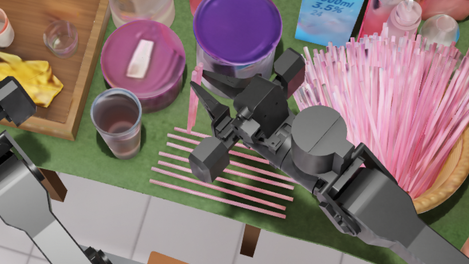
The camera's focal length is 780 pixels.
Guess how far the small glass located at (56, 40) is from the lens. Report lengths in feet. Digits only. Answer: 4.8
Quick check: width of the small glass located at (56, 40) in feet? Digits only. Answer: 0.2
